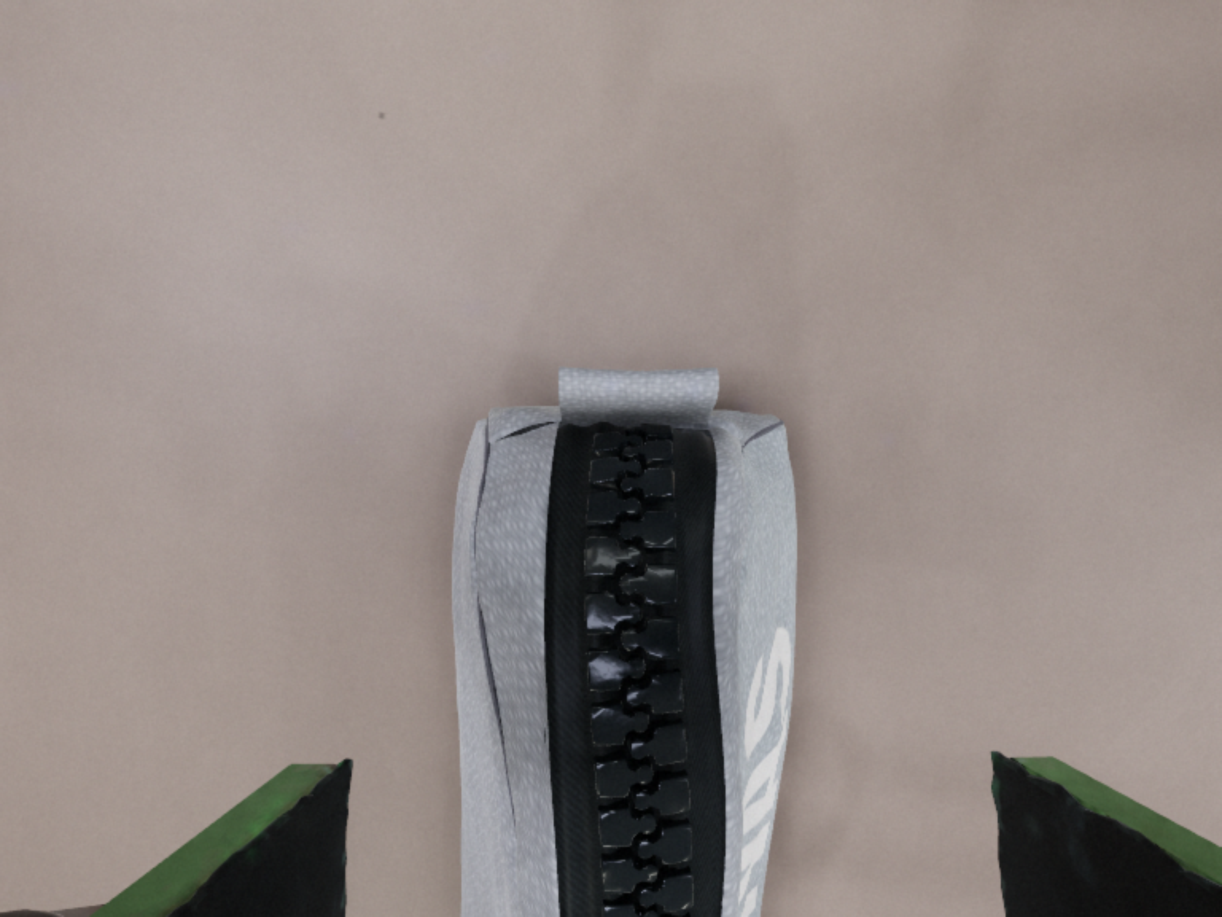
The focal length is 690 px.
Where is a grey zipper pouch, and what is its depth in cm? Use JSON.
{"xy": [659, 553], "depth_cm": 10.8}
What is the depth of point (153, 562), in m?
0.192
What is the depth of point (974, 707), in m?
0.200
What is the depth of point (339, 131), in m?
0.177
